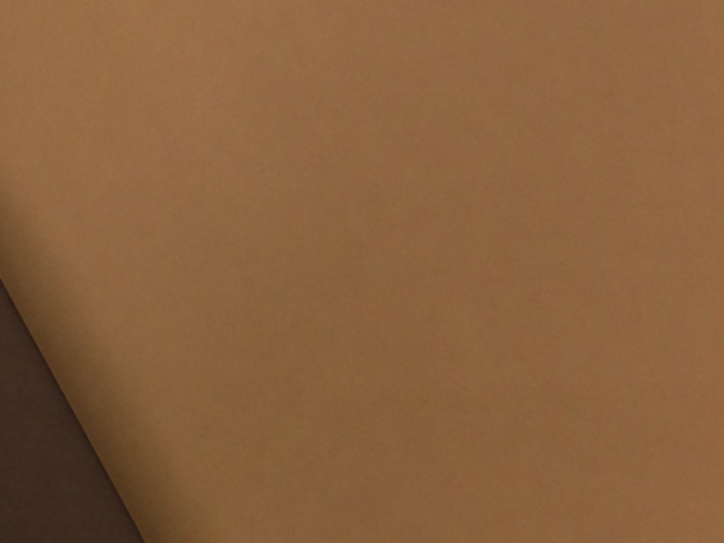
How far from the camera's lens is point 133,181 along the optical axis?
7.80 inches

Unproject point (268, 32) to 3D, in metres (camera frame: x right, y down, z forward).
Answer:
(-0.010, -0.025, 0.196)

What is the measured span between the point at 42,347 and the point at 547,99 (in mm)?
59

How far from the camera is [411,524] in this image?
20.3 cm

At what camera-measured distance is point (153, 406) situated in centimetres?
20.1

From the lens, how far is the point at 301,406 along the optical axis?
20.1cm

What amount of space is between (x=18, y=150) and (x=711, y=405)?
0.077 metres

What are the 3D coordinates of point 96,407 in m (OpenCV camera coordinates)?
(-0.028, 0.014, 0.201)

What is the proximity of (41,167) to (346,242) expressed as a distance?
3.2 cm

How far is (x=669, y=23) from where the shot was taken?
19.6cm

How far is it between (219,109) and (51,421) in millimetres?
36

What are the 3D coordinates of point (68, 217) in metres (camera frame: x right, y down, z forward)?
(-0.030, -0.006, 0.198)

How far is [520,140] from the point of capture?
197mm

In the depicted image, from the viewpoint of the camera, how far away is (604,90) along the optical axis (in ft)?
0.646

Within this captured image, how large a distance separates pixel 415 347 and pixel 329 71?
0.030 m

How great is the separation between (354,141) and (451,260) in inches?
0.63

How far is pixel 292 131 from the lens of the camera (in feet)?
0.648

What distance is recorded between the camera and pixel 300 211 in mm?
198
